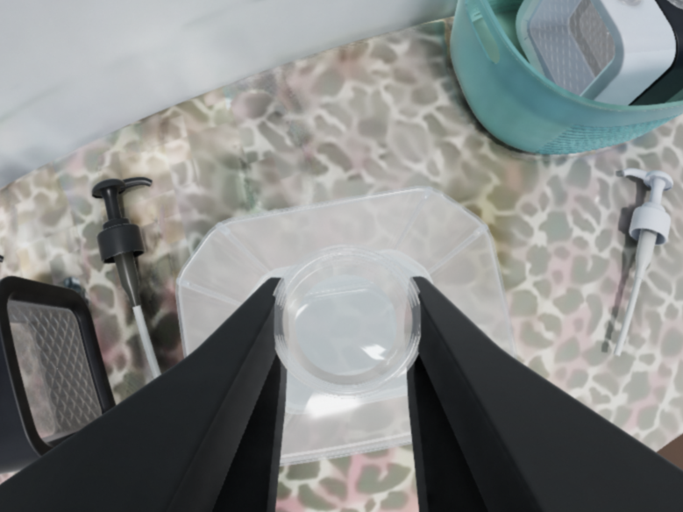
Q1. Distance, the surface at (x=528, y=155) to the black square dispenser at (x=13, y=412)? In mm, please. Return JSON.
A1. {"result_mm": 355}

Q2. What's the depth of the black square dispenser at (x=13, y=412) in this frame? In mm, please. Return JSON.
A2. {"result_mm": 177}

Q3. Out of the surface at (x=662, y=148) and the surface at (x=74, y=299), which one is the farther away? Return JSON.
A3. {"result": "surface at (x=662, y=148)"}

